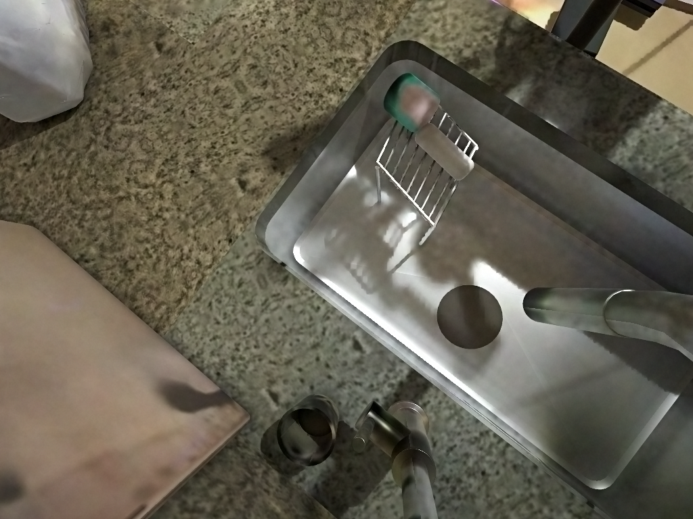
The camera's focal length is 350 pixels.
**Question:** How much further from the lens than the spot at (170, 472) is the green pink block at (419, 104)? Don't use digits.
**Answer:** Fourteen centimetres

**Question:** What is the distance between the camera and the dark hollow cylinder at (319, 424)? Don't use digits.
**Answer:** Forty-one centimetres

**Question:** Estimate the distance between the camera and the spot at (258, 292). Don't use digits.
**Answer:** Forty-four centimetres

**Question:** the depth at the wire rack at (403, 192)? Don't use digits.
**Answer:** Forty-six centimetres

